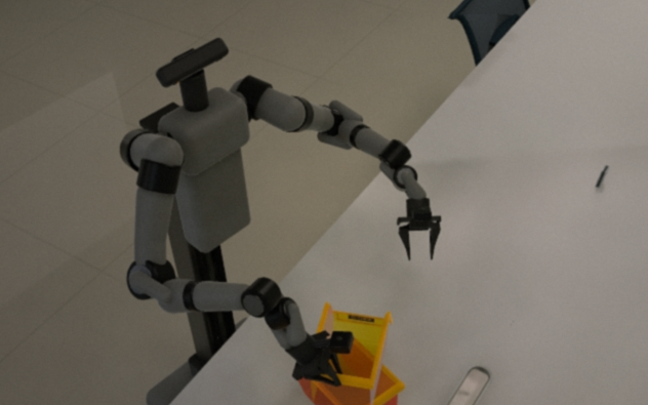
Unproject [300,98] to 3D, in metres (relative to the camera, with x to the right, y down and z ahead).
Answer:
(-0.056, -0.250, 2.018)

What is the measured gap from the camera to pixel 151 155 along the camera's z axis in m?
1.746

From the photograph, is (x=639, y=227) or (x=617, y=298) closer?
(x=617, y=298)

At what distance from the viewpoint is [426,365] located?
205.4 cm

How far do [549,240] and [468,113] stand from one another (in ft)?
2.061

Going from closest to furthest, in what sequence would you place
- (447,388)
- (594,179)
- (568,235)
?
1. (447,388)
2. (568,235)
3. (594,179)

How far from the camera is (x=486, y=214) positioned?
2440mm

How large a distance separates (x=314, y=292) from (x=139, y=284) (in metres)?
0.625

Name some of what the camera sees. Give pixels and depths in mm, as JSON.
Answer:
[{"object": "cable port", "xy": [473, 392], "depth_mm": 1990}]

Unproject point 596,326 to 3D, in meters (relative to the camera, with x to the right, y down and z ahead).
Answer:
(0.689, 0.314, 2.120)

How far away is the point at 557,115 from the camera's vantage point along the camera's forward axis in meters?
2.778

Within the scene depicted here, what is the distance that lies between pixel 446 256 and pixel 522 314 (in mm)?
274

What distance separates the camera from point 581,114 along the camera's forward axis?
2.776 meters

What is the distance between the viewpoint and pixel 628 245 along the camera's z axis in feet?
7.623

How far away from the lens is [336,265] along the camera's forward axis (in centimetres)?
231.8

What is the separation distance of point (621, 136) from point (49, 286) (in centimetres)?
222.2

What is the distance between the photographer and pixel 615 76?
2.929 metres

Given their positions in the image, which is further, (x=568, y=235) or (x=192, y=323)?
(x=192, y=323)
